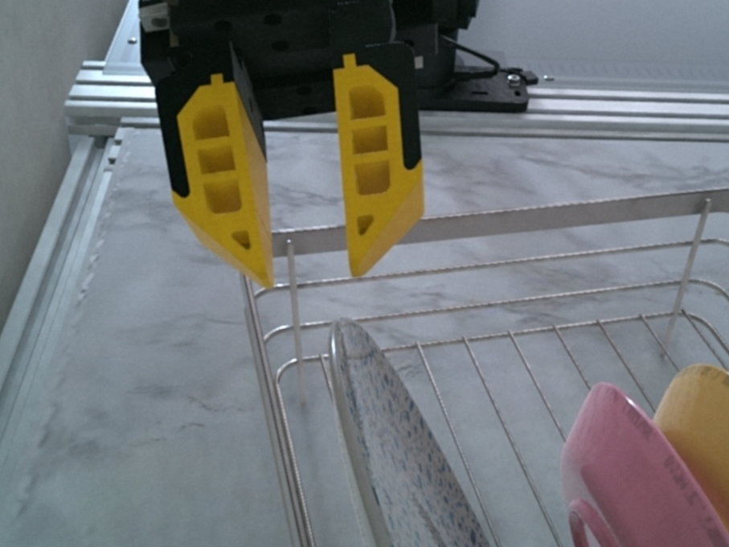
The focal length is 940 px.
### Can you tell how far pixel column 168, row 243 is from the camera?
68.0 cm.

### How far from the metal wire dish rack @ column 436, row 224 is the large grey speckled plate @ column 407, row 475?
19.5 cm.

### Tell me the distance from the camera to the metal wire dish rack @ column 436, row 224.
51.9 cm.

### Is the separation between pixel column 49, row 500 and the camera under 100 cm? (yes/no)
Yes.

